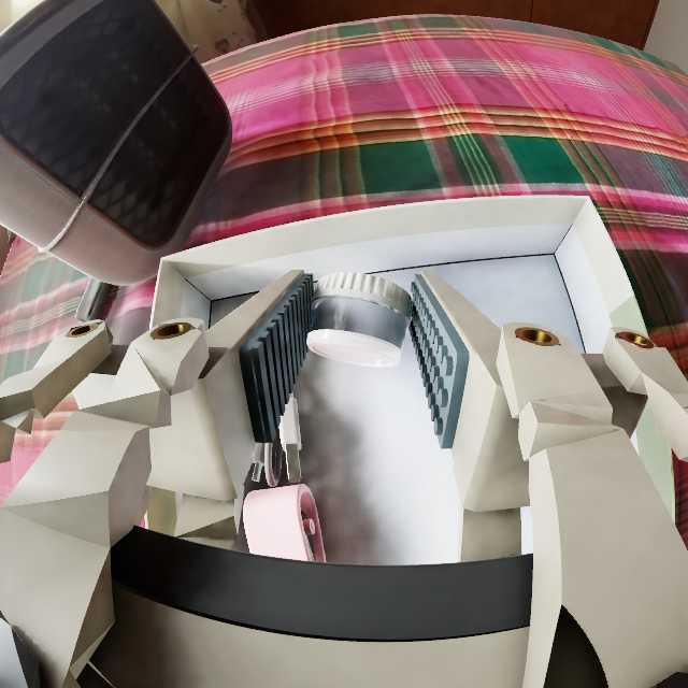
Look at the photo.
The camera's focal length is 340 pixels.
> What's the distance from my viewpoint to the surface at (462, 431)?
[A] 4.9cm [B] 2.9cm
A
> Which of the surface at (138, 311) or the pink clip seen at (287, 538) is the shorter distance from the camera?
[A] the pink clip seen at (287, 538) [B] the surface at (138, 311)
A
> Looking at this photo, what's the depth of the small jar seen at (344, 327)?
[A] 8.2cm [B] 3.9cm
A
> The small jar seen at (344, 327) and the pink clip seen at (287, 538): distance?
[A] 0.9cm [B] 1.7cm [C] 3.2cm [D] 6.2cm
D
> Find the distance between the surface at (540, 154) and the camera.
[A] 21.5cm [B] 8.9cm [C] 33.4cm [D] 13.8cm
D
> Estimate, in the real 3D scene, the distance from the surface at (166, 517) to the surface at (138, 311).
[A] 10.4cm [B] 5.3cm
A
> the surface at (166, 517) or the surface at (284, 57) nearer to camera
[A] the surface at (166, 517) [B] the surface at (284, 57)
A
